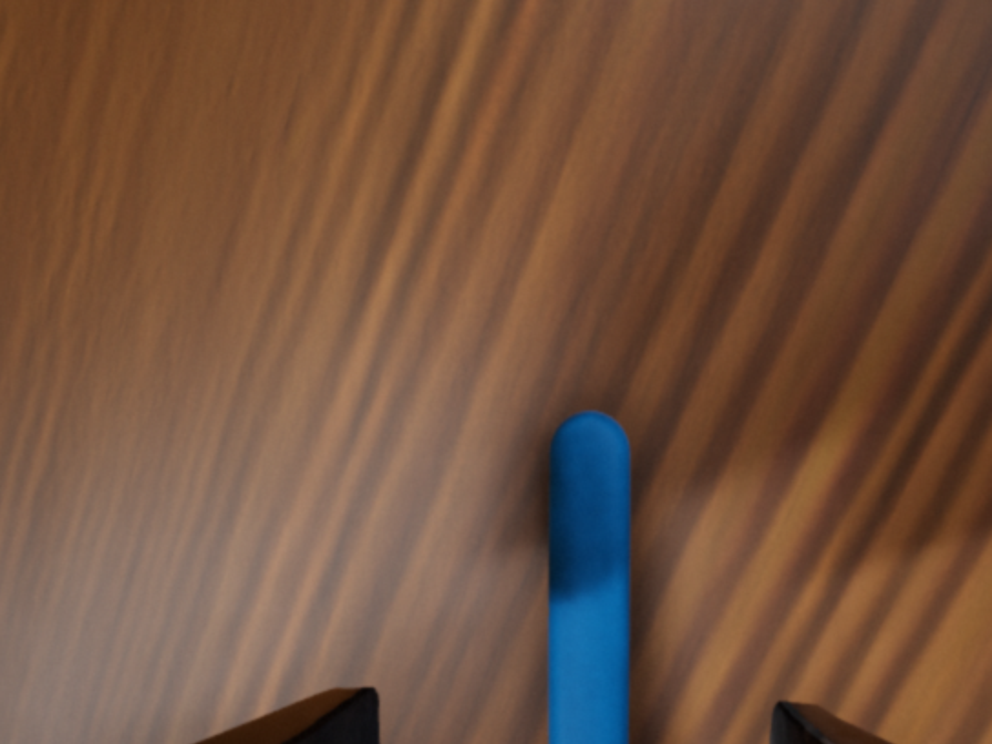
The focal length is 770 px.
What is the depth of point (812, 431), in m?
0.100
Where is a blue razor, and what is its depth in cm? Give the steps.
Position in the image: (597, 531)
Edge pixels: (549, 716), (629, 716)
Size in pixels = 629 − 549 = 80 px
Physical size ≈ 1.0 cm
Depth = focal length × physical size / size in pixels = 770 × 1.0 / 80 = 9.6 cm
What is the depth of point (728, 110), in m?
0.091
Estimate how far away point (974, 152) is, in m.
0.092
